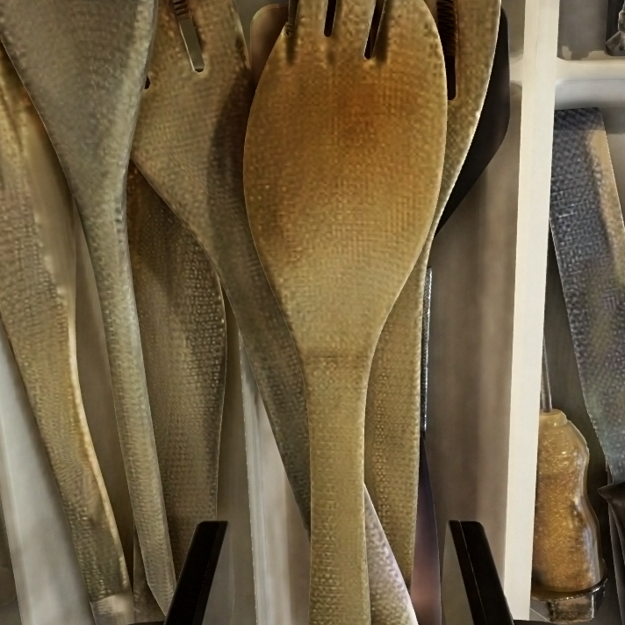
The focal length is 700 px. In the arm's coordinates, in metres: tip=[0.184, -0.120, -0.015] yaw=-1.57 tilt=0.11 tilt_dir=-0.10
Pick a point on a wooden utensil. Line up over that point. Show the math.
Wooden utensil: at (374, 154)
Going straight down, the gripper lands at: (337, 422)
Gap right in the image ≈ 0.010 m
Gap up in the image ≈ 0.082 m
Image right, in the arm's axes = (cos(yaw), sin(yaw)) = (cos(-1.57), sin(-1.57)) = (0.001, -1.000)
Image up, in the arm's axes = (-sin(yaw), cos(yaw)) = (1.000, 0.001)
Move = gap right * image right + gap up * image up = 0.010 * (0.001, -1.000) + 0.082 * (1.000, 0.001) = (0.082, -0.010) m
New position = tip + move = (0.184, -0.120) + (0.082, -0.010) = (0.266, -0.130) m
Distance to move = sqrt(0.082^2 + (-0.010)^2) = 0.083 m
Already lined up (within 0.02 m)? 0.083 >= 0.02, so no
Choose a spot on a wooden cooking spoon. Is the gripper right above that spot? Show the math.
Wooden cooking spoon: at (75, 60)
Going straight down, the gripper lands at: (337, 422)
Gap right in the image ≈ -0.077 m
Gap up in the image ≈ 0.108 m
Image right, in the arm's axes = (cos(yaw), sin(yaw)) = (cos(-1.57), sin(-1.57)) = (0.001, -1.000)
Image up, in the arm's axes = (-sin(yaw), cos(yaw)) = (1.000, 0.001)
Move = gap right * image right + gap up * image up = -0.077 * (0.001, -1.000) + 0.108 * (1.000, 0.001) = (0.108, 0.077) m
New position = tip + move = (0.184, -0.120) + (0.108, 0.077) = (0.292, -0.043) m
Distance to move = sqrt(0.108^2 + 0.077^2) = 0.133 m
Lined up (within 0.02 m)? 0.133 >= 0.02, so no
